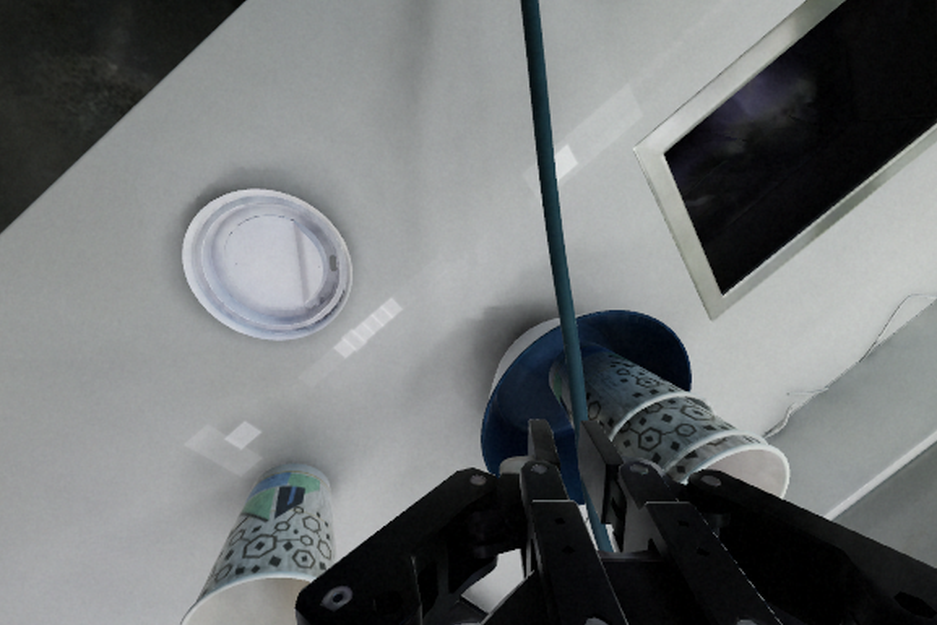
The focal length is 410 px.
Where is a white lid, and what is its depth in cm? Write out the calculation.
Location: (239, 267)
Edge pixels: (214, 317), (319, 212)
Span in the image = √((319 - 214)² + (317 - 212)²) = 148 px
Physical span ≈ 9.3 cm
Depth = focal length · physical span / span in the image = 410 · 9.3 / 148 = 25.8 cm
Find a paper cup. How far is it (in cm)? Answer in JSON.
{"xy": [281, 505], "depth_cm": 28.4}
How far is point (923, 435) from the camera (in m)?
0.405
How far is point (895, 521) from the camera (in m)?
0.386
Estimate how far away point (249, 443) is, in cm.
31.6
